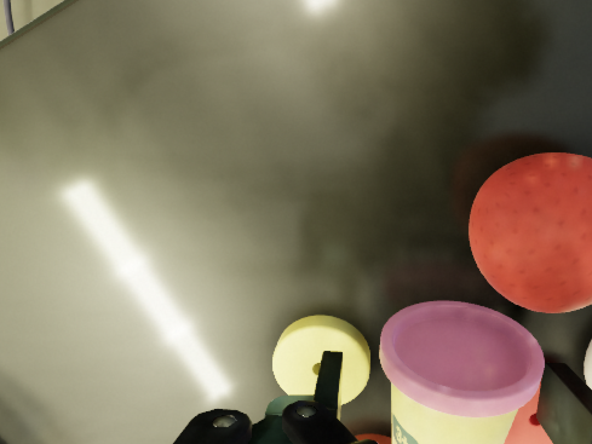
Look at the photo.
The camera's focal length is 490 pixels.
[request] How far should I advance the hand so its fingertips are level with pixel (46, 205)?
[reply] 1.6 centimeters.
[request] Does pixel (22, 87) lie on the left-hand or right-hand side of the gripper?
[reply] Left.
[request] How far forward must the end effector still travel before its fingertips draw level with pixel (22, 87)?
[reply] 1.0 centimeters.
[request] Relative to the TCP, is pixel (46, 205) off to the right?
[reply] No.
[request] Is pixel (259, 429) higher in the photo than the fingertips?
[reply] No.
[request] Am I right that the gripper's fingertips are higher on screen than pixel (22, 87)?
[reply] No.
